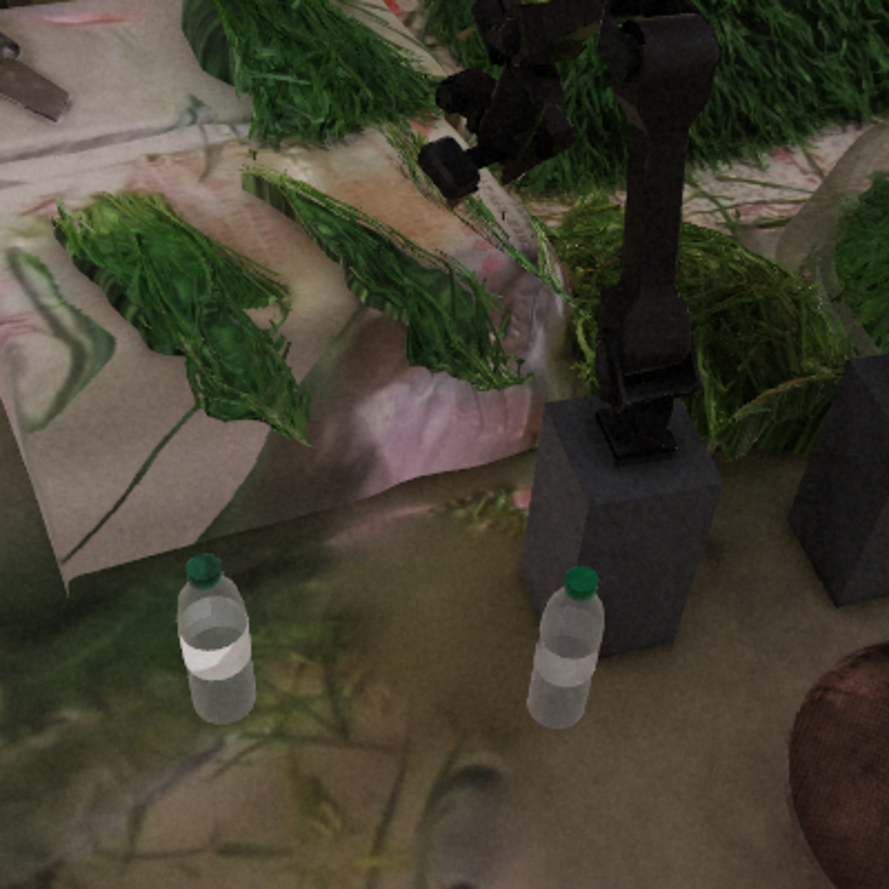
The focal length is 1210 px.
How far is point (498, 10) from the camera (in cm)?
123.5
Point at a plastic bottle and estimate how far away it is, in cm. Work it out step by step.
Position in the image: (216, 692)
Edges: (184, 656), (251, 645)
Size in the image = sqrt((251 - 184)**2 + (656 - 645)**2) = 68 px
True size ~ 6.1 cm
Distance = focal length * true size / size in the image = 1210 * 6.1 / 68 = 108.5 cm
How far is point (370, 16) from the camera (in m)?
1.700
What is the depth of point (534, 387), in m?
1.433
